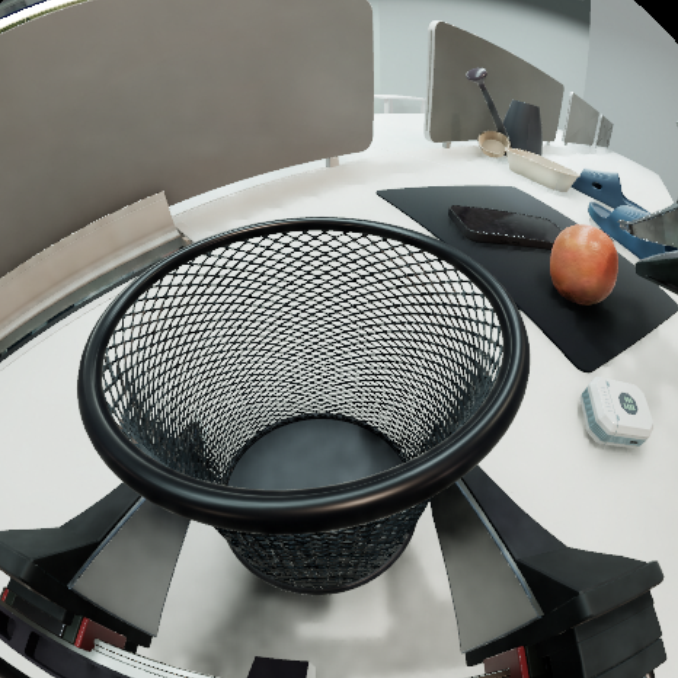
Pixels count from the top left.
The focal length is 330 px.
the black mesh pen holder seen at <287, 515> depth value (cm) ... 3.0
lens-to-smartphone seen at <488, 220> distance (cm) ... 34.9
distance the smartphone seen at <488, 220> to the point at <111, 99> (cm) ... 47.6
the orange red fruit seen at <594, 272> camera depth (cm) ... 21.9
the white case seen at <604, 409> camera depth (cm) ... 15.4
